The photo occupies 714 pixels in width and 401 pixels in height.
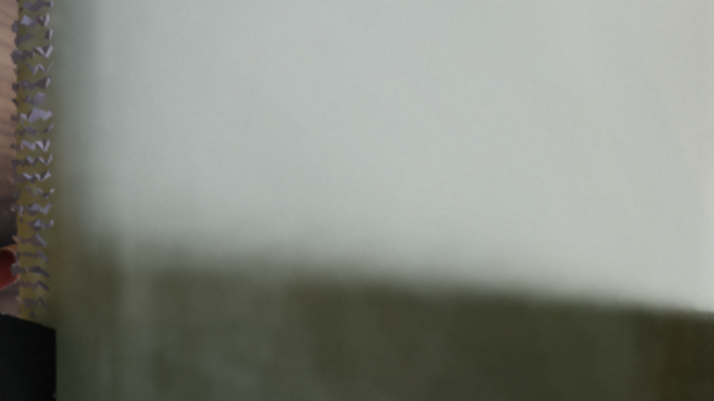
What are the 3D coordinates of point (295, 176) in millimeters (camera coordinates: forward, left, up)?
(70, 5, 2)

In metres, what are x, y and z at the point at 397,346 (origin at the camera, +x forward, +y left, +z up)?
(0.070, -0.004, -0.013)

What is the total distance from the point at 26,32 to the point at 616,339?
59 millimetres

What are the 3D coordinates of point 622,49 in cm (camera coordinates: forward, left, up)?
(6.9, -2.3, 1.3)

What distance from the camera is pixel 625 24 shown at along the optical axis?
0.069 m

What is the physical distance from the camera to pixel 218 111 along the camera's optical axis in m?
0.070

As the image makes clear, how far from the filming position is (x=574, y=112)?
7.0cm

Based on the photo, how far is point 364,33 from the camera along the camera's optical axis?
0.228 ft

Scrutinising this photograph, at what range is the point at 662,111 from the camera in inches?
2.74

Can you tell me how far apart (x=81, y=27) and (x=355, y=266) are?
0.032 m

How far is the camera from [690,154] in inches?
2.75

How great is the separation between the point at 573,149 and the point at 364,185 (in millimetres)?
18

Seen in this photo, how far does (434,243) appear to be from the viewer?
7.0 cm

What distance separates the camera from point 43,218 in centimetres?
7.1

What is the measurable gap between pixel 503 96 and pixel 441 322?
0.067ft

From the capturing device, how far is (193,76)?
70 millimetres

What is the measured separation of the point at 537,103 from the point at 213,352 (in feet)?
0.117
